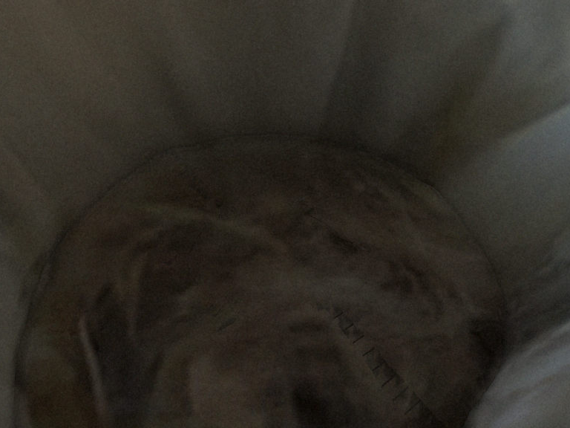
Prompt: How much farther off is the surface at (447, 275) than the surface at (490, 422), in mm? Format: JSON
Response: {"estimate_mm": 49}

Prompt: How much farther off is the surface at (213, 119) than the surface at (314, 278), in mm? Format: JSON
Response: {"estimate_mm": 62}

Prompt: is the surface at (562, 275) closer than 200 mm to the camera
Format: JSON
Response: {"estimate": true}

Prompt: Can you tell how far the surface at (522, 284) is from the camera, in mm? Format: JSON
Response: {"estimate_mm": 126}

